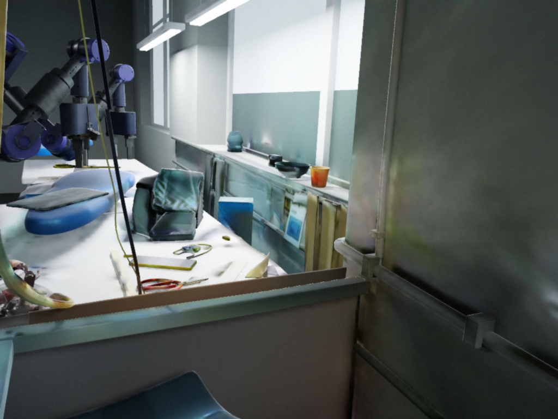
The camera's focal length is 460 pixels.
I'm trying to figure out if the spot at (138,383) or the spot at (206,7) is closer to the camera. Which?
spot at (138,383)
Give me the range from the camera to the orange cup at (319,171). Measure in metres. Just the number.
1.64
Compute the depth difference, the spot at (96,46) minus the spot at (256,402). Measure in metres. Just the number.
0.24
